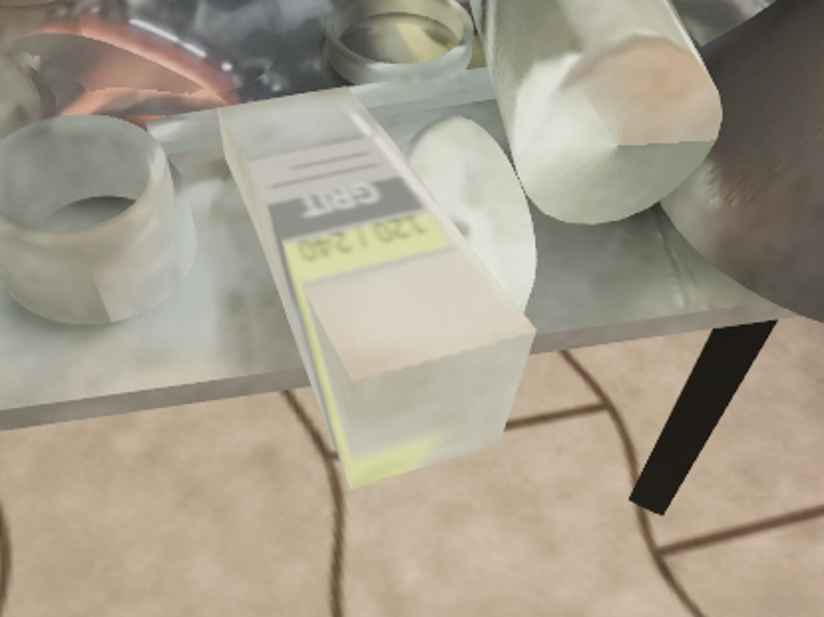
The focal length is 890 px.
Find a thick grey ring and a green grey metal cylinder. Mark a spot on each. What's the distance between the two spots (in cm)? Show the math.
Thick grey ring: pixel (62, 269), depth ~ 29.6 cm
Green grey metal cylinder: pixel (643, 128), depth ~ 30.9 cm
Difference across the image ~ 20.4 cm
Depth difference = 30.9 - 29.6 = 1.3 cm
Distance = sqrt(difference across the image**2 + depth difference**2) = sqrt(20.4**2 + 1.3**2) = 20.4 cm
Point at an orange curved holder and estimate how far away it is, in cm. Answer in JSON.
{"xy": [112, 92], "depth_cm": 38.0}
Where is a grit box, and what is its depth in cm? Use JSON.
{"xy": [434, 377], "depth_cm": 24.4}
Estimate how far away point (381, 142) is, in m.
0.32
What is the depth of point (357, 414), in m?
0.25
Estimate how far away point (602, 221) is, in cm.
35.0
